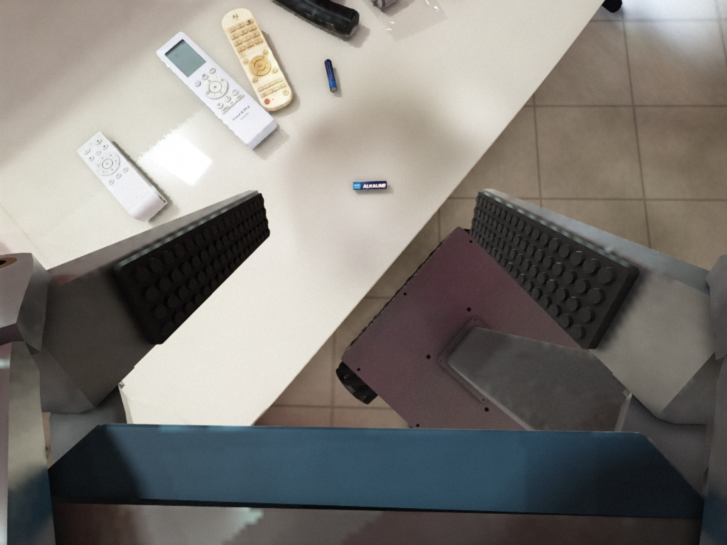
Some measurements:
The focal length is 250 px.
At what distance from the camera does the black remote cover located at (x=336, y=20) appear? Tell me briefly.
The black remote cover located at (x=336, y=20) sits 35.9cm from the camera.
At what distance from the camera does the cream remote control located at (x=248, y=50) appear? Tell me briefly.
The cream remote control located at (x=248, y=50) sits 33.9cm from the camera.
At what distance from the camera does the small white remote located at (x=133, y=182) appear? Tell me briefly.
The small white remote located at (x=133, y=182) sits 31.9cm from the camera.
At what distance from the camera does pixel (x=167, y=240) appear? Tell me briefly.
Pixel (x=167, y=240) sits 6.1cm from the camera.
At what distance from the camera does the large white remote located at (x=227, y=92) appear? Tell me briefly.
The large white remote located at (x=227, y=92) sits 33.1cm from the camera.
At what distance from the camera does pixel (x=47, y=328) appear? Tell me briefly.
Pixel (x=47, y=328) sits 3.9cm from the camera.
